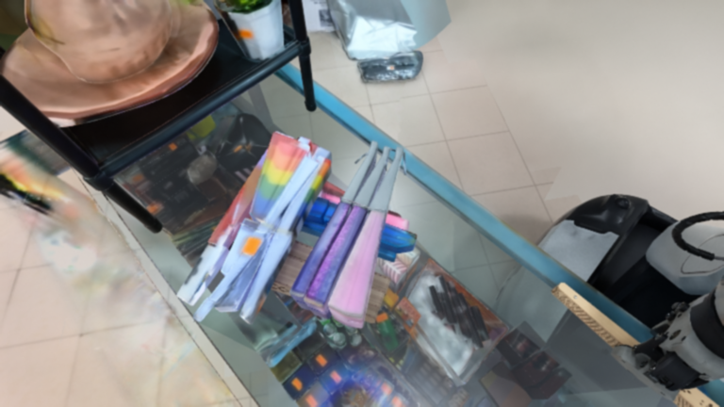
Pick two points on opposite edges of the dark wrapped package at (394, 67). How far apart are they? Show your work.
True size ≈ 32.3 cm
Edges: (363, 74), (422, 62)
Size in pixels = √((422 - 363)² + (74 - 62)²) = 60 px
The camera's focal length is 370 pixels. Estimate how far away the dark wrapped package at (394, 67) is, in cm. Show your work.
Distance from the camera = focal length · true size / size in pixels = 370 · 32.3 / 60 = 199.2 cm
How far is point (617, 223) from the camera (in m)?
1.10
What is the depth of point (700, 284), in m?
0.62
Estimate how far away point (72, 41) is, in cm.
36.5
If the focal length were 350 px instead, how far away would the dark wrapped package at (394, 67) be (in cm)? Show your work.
Distance from the camera = focal length · true size / size in pixels = 350 · 32.3 / 60 = 188.4 cm
